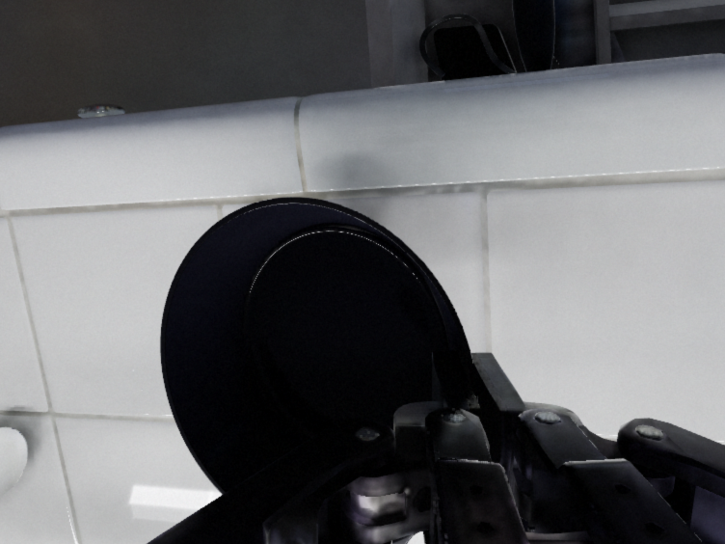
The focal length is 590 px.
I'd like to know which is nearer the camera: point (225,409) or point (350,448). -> Point (350,448), by the look of it.
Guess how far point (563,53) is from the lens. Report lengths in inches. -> I'd estimate 13.6 in.
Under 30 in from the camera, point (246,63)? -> Nope.
